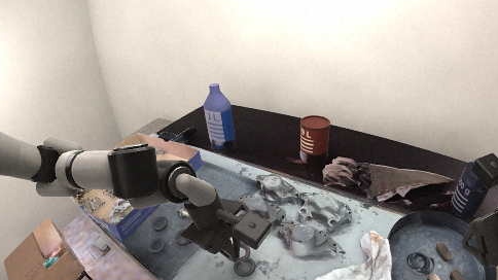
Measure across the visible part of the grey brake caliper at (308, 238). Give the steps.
Real size ≈ 6.0 cm
Edge pixels: (303, 256), (312, 227)
Apparent size = sqrt((312 - 303)^2 + (256 - 227)^2) = 30 px
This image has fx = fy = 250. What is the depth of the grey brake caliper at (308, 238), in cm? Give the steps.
Depth = focal length * real size / apparent size = 250 * 6.0 / 30 = 50.0 cm
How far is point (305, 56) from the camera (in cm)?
86.9
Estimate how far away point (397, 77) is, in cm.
75.3
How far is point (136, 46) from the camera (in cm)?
127.4
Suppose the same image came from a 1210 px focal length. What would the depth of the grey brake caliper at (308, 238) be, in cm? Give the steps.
Depth = focal length * real size / apparent size = 1210 * 6.0 / 30 = 242.0 cm
